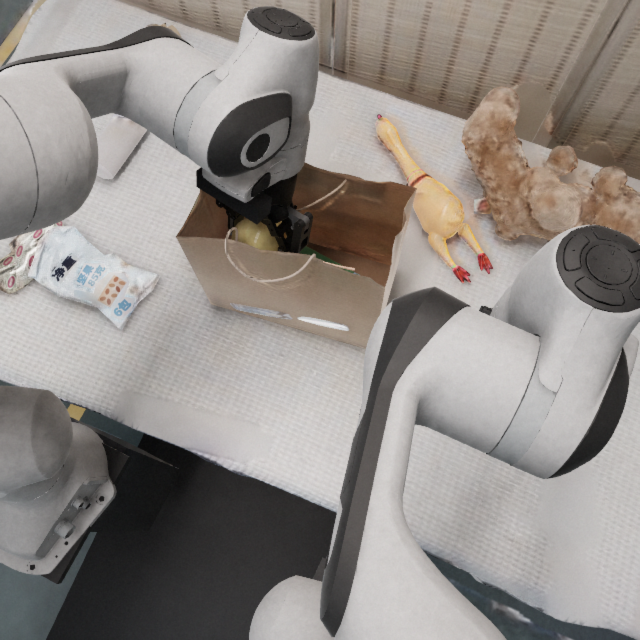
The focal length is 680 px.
the surface at (16, 443) camera range: 670 mm
the lumpy brown toy seen at (542, 195) depth from viewpoint: 1005 mm
closer to camera (the surface at (410, 586) vs the surface at (617, 178)): The surface at (410, 586)
